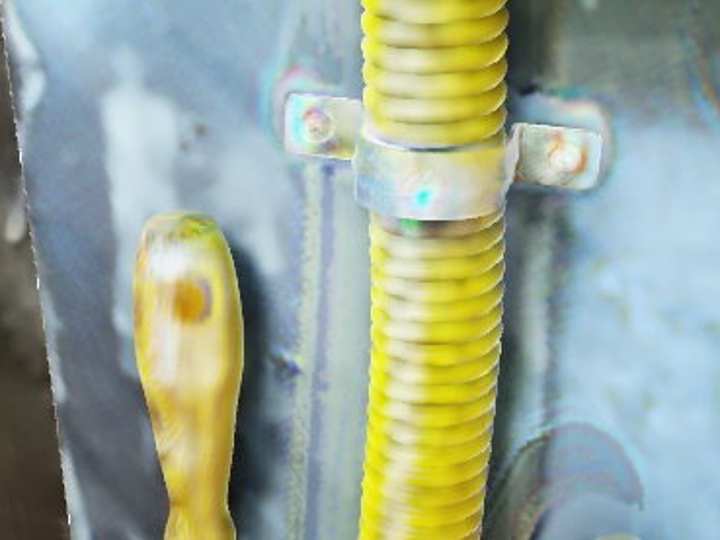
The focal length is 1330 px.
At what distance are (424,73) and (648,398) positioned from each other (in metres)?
0.09

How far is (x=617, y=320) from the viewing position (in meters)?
0.26

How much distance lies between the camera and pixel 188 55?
0.831ft

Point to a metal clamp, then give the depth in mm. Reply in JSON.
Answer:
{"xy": [400, 193], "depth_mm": 223}

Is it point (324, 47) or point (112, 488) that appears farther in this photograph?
point (112, 488)

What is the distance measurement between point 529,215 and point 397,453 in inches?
2.03

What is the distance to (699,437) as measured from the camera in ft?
0.86

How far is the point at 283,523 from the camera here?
11.54 inches

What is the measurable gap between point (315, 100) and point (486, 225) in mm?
42

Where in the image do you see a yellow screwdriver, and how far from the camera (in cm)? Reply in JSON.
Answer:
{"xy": [198, 371], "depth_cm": 25.9}

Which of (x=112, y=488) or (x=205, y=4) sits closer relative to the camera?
(x=205, y=4)

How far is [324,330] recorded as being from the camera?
27.1 centimetres

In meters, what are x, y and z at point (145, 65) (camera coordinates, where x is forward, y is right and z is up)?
(0.256, -0.041, 0.039)

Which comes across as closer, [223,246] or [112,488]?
[223,246]

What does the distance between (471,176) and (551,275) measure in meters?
0.04

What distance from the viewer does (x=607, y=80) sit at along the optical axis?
0.784ft

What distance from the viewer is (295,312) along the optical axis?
0.889ft

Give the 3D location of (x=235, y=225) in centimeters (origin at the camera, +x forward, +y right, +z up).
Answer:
(26.6, -2.5, 0.9)

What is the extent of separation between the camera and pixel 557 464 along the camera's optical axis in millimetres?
273
